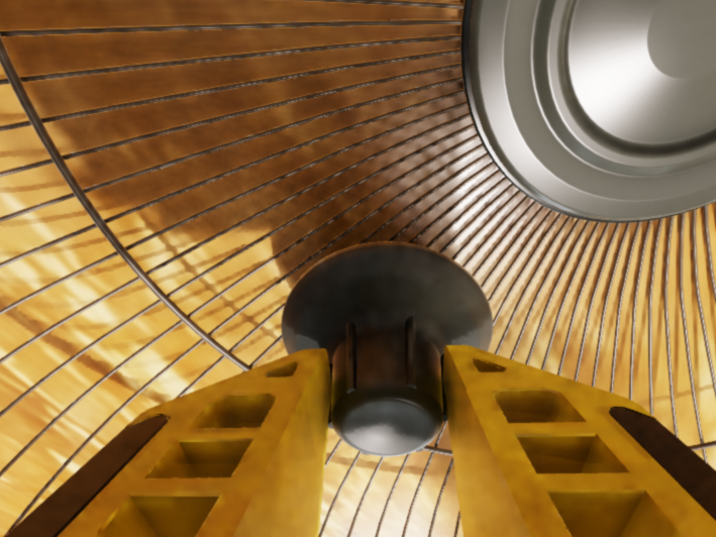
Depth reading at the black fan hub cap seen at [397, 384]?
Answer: 8.7 centimeters.
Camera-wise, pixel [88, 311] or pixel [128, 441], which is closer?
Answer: Pixel [128, 441].
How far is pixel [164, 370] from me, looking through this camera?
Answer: 13.5 centimeters.
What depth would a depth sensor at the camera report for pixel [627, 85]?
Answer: 10.1 centimeters.
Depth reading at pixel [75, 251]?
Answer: 13.9 centimeters.
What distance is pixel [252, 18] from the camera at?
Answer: 10.2 centimeters.
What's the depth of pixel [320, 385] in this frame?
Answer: 8.9 centimeters.
